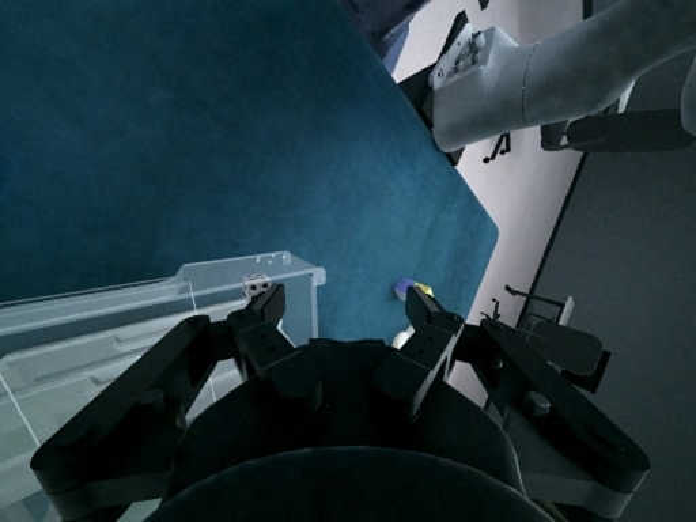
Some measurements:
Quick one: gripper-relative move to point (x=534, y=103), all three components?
Should be 27.6 cm to the right, 20.0 cm up and 21.3 cm forward.
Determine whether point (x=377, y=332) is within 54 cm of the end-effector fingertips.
Yes.
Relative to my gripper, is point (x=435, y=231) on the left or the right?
Right, I think.
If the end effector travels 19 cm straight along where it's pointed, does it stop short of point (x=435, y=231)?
Yes.
